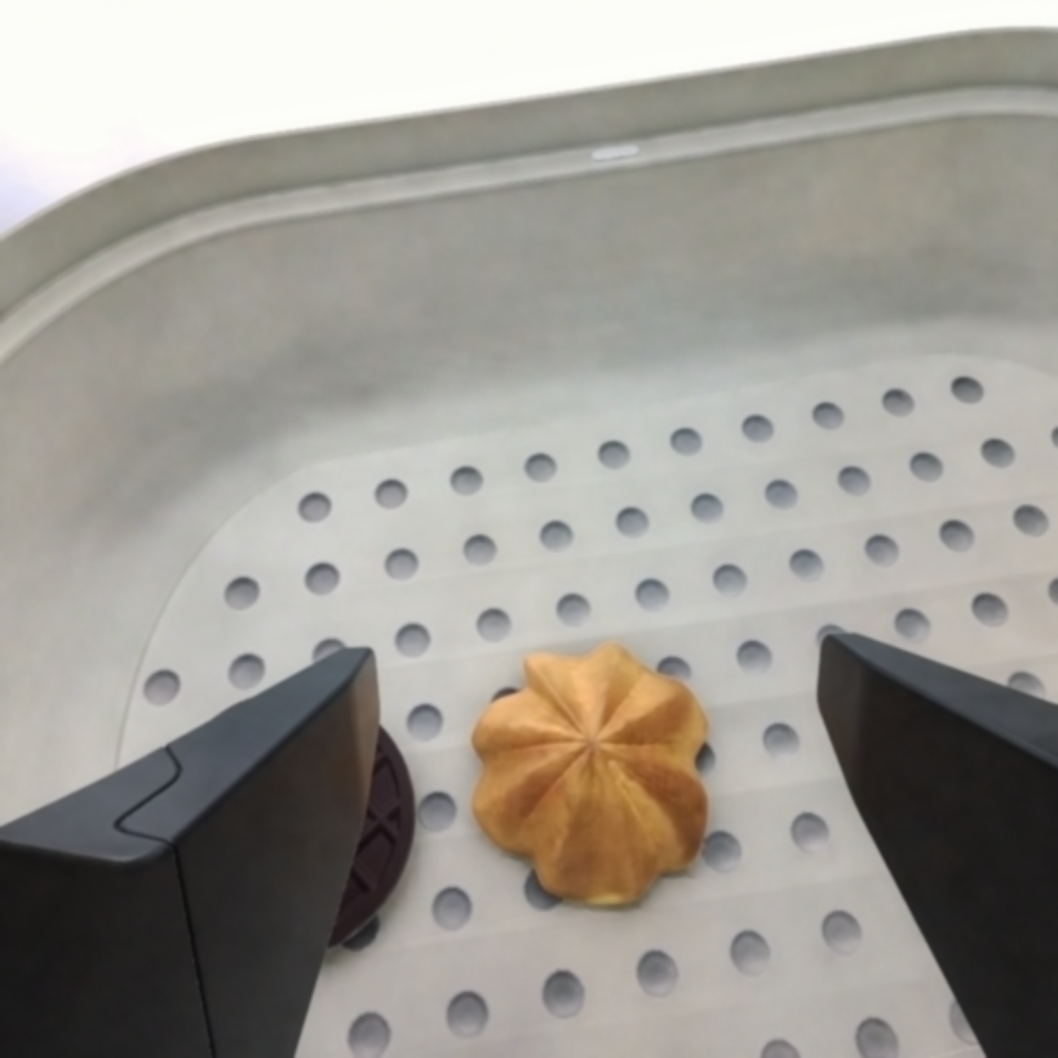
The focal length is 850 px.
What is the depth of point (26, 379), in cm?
15.2
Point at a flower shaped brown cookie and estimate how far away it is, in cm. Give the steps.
Position in the image: (623, 809)
Edge pixels: (589, 652), (589, 903)
Size in the image = 903 - 652 = 251 px
True size: about 4.2 cm
Depth = focal length * true size / size in the image = 850 * 4.2 / 251 = 14.2 cm
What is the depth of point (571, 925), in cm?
14.2
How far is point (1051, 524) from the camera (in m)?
0.172
